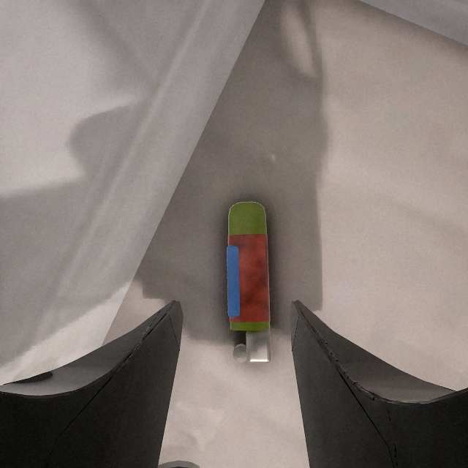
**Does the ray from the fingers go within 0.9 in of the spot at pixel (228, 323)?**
nope

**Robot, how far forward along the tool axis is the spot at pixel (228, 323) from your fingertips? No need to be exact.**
1 in

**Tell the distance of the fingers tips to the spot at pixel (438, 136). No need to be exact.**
6 in

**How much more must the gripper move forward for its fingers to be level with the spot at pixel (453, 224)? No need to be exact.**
2 in

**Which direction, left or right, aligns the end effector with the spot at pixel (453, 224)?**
right

